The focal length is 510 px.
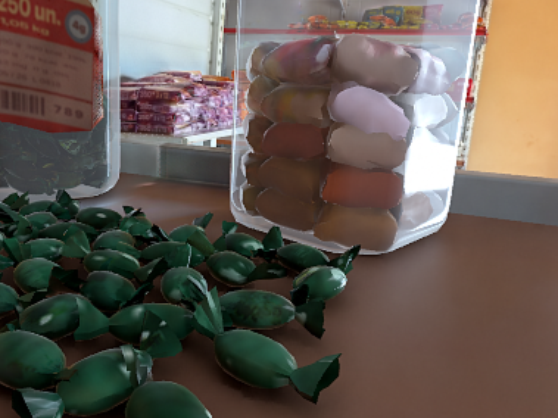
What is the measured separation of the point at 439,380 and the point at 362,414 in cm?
3.2

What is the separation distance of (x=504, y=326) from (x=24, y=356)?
0.163 metres

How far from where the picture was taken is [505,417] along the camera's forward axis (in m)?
0.142

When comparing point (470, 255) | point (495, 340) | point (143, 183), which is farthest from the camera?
point (143, 183)

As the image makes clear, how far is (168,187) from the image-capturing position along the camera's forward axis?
15.27 inches

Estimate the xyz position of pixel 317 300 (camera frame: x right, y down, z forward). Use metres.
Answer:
(0.013, 0.031, 0.177)

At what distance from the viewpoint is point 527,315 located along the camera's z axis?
0.208 metres

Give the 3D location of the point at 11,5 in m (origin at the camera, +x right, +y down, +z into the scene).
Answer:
(-0.149, -0.114, 0.273)

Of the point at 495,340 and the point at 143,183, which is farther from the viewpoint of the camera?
the point at 143,183

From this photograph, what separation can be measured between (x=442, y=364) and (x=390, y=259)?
3.83 inches

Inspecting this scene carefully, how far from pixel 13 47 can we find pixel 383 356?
25.5 cm

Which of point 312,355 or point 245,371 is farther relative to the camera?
point 312,355

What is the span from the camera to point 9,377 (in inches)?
4.94

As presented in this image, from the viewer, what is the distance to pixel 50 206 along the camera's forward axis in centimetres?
26.9

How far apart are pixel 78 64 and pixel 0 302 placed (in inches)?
7.58

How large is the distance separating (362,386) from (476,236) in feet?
0.626

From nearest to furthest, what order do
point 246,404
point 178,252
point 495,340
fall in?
point 246,404 → point 495,340 → point 178,252

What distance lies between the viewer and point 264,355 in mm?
139

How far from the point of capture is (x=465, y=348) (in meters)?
0.178

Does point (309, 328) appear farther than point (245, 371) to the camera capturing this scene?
Yes

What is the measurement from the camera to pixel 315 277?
0.198m

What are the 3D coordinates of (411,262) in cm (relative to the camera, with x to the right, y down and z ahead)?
(6.4, 2.6, 25.9)

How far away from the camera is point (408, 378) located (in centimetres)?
15.6
